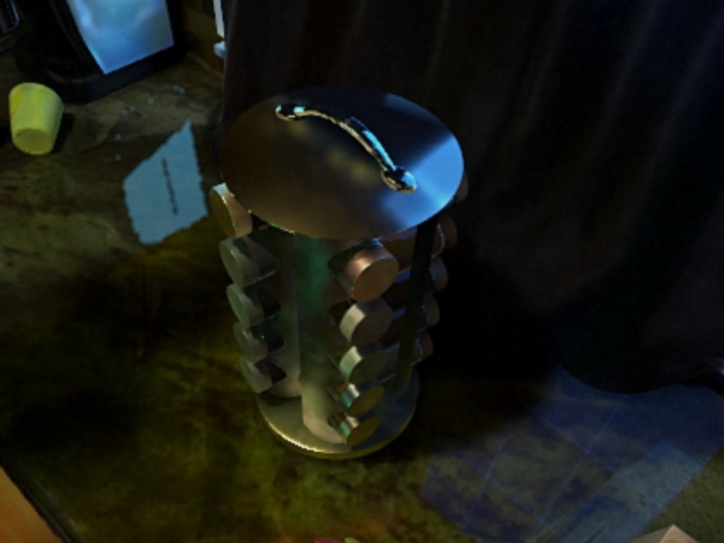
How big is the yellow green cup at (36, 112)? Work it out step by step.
Physical size ≈ 10.3 cm
Edges: (36, 84), (36, 154)
Size in pixels = 154 − 84 = 70 px
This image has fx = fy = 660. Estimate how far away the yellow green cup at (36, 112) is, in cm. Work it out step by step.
Depth = focal length × physical size ÷ size in pixels = 660 × 10.3 ÷ 70 = 97.1 cm
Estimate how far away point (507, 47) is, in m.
0.671
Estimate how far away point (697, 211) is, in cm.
62.4
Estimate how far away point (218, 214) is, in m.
0.527
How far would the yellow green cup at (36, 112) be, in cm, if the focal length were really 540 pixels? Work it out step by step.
Depth = focal length × physical size ÷ size in pixels = 540 × 10.3 ÷ 70 = 79.5 cm
